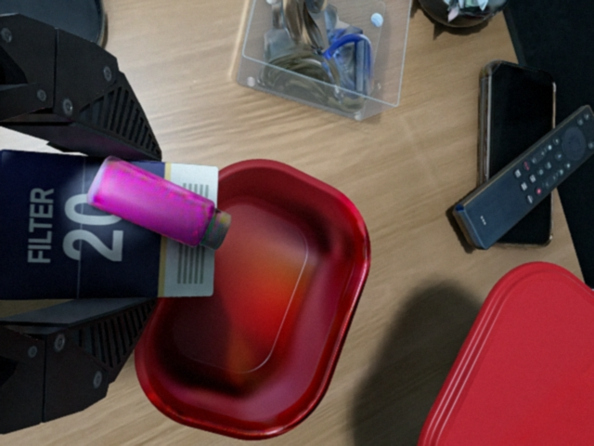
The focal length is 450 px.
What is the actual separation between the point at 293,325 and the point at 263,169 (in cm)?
12.0

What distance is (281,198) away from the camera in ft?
1.020

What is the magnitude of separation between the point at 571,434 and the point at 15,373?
0.269m

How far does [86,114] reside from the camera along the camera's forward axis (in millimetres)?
142

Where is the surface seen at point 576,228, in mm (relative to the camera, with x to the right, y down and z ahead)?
(318, 6, 514)

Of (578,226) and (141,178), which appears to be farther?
(578,226)

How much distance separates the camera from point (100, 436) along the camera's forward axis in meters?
0.289

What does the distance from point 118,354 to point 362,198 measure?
23.7 cm

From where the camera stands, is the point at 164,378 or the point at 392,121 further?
the point at 392,121

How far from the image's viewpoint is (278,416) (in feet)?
0.923

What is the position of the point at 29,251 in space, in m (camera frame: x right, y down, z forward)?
(-0.102, 0.011, 0.172)

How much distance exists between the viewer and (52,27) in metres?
0.123

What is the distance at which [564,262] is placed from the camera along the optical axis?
0.437 m

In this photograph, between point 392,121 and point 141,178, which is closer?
point 141,178

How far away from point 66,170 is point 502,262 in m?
0.365

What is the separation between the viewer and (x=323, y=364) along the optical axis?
29.0 centimetres

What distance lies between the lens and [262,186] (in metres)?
0.301
